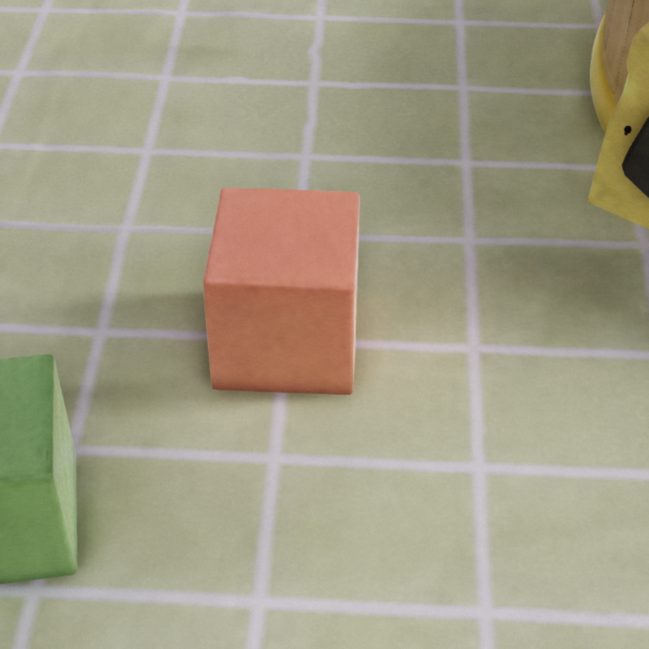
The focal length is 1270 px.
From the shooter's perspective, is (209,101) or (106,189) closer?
(106,189)

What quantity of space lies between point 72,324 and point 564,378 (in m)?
0.125

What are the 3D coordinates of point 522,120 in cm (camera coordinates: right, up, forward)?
(6.1, 6.3, 39.0)

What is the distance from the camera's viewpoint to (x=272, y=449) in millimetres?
295

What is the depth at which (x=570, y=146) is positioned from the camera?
1.248 feet

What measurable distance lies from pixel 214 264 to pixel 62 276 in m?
0.066

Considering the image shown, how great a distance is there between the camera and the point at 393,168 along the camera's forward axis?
37.3 cm

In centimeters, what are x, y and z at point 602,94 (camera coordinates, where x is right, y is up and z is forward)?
(8.4, 7.0, 38.5)

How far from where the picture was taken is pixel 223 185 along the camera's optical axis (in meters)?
0.366

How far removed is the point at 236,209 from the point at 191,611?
0.314 ft

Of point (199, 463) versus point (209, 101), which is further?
point (209, 101)

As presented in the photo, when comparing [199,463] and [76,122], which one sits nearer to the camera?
[199,463]

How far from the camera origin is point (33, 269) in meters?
0.339

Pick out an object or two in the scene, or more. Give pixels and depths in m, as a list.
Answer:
- red block (261, 320): 0.292 m

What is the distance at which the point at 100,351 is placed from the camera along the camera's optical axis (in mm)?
318

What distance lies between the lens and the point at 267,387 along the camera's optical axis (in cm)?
30.7

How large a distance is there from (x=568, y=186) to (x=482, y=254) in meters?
0.043

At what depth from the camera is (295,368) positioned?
0.991 feet
